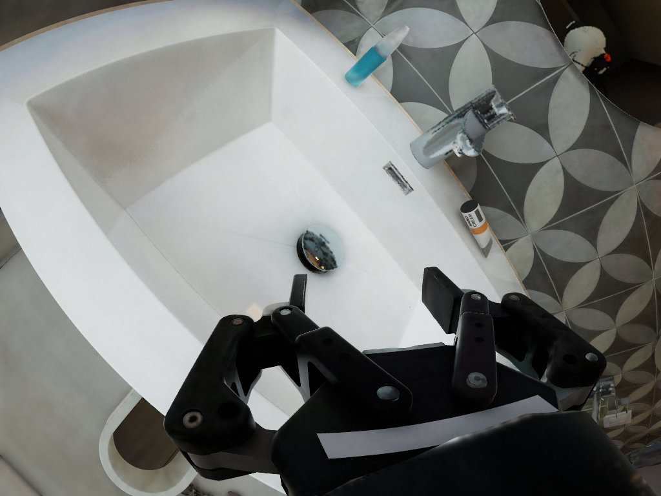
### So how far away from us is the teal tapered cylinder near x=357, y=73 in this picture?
14.3 in.

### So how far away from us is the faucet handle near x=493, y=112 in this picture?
12.2 in.

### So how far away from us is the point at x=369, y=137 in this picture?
15.1 in.

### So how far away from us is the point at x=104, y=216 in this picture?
6.7 in.

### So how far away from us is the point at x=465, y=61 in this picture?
13.8 in.

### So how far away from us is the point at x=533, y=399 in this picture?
2.5 in.

